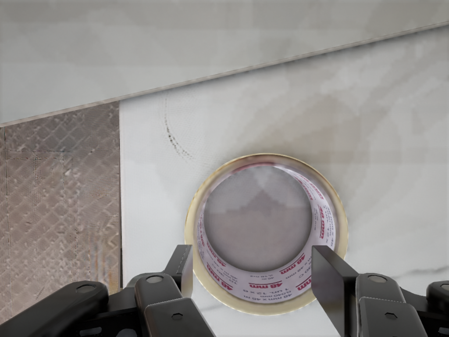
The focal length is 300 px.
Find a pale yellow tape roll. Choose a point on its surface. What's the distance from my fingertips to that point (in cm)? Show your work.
Where the fingertips would meet: pixel (251, 263), depth ≈ 14.0 cm
Pale yellow tape roll: pixel (288, 280), depth ≈ 19.1 cm
Forward = object depth - fingertip depth = 19.1 - 14.0 = 5.1 cm
Right of the fingertips ≈ 2.8 cm
Down from the fingertips ≈ 2.7 cm
Distance = √(forward² + right² + down²) = √(5.1² + 2.8² + 2.7²) = 6.4 cm
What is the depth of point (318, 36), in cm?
20.1
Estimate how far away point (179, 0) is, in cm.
19.9
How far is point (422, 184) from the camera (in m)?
0.214
